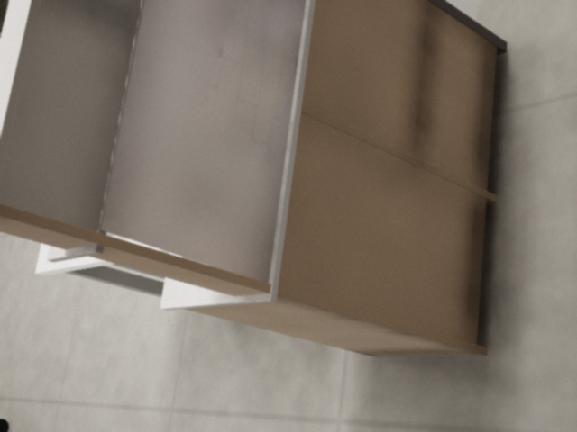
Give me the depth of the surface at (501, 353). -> 159 centimetres
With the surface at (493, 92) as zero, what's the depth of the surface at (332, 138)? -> -31 centimetres
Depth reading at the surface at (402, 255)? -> 149 centimetres
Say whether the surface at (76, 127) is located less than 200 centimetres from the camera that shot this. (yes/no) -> yes
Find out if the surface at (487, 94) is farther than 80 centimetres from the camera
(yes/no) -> yes
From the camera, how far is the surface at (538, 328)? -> 155 centimetres
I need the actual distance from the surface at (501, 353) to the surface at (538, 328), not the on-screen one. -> 8 centimetres
